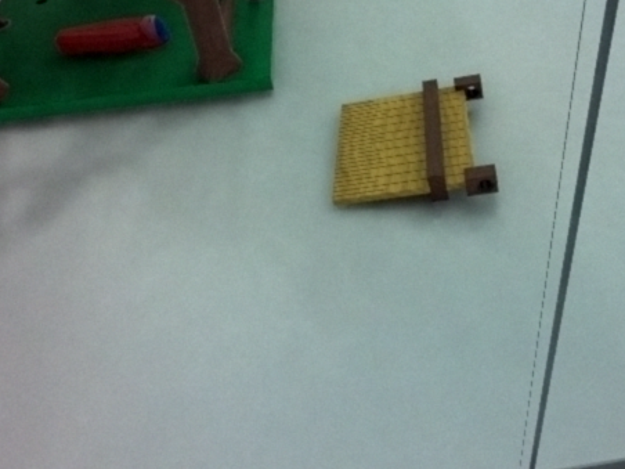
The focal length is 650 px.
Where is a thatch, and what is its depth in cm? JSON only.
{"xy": [440, 159], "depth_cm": 37.7}
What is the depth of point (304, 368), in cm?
31.0
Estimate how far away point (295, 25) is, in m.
0.545
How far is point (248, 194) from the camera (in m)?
0.400
